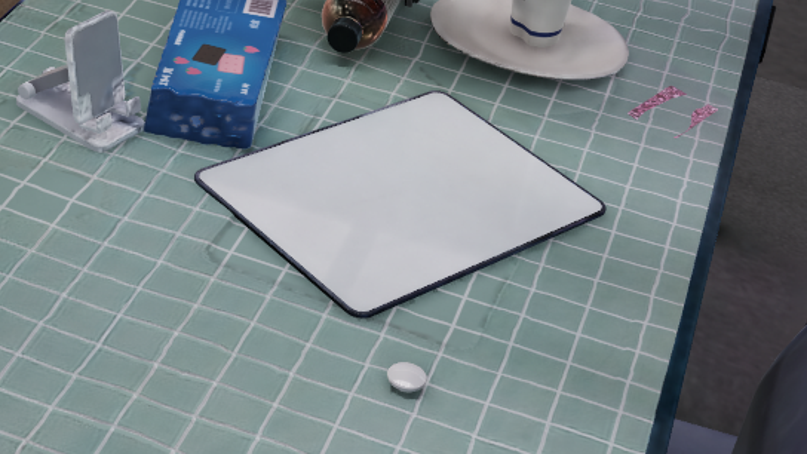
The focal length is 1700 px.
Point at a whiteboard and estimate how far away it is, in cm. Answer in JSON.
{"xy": [410, 230], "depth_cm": 140.7}
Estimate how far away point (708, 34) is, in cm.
179.6
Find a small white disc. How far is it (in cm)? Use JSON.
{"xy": [414, 380], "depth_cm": 124.1}
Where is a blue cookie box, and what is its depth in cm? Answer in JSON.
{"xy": [215, 21], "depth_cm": 155.6}
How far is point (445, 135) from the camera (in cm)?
153.9
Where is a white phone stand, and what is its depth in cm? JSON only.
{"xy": [85, 104], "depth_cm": 143.5}
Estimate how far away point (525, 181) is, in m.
1.497
